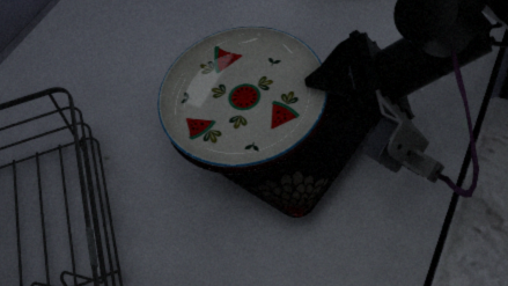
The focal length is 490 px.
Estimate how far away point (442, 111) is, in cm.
67.9
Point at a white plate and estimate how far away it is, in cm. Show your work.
Position in the image: (210, 114)
Endpoints: (158, 113), (305, 85)
Size in the image = sqrt((305 - 158)^2 + (113 - 85)^2) = 150 px
Actual size: about 17.7 cm
Distance = focal length * actual size / size in the image = 490 * 17.7 / 150 = 57.8 cm
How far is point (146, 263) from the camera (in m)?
0.596
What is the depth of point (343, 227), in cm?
60.3
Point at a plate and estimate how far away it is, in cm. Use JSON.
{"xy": [325, 114], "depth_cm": 56.4}
